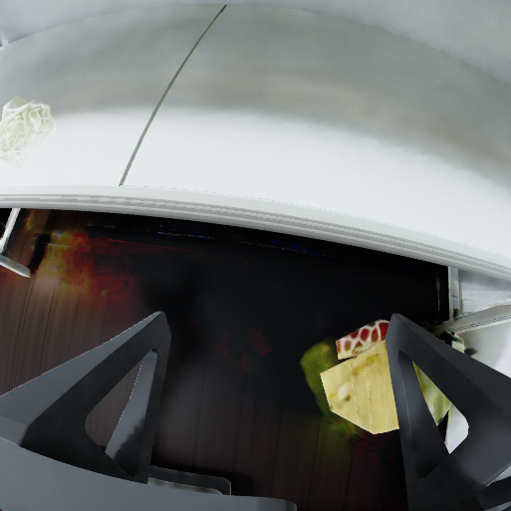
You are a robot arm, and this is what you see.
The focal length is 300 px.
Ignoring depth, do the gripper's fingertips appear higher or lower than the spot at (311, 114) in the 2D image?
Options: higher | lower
lower
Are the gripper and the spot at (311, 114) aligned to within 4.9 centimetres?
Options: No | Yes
No
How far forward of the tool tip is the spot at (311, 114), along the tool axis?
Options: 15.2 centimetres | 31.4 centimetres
31.4 centimetres
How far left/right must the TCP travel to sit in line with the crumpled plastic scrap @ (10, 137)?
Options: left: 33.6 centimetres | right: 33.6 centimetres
left: 33.6 centimetres
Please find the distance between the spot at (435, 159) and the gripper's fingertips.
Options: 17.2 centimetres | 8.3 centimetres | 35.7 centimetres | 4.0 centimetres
35.7 centimetres
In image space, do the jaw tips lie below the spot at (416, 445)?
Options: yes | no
no
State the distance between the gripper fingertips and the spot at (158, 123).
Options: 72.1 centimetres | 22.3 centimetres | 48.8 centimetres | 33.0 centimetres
33.0 centimetres
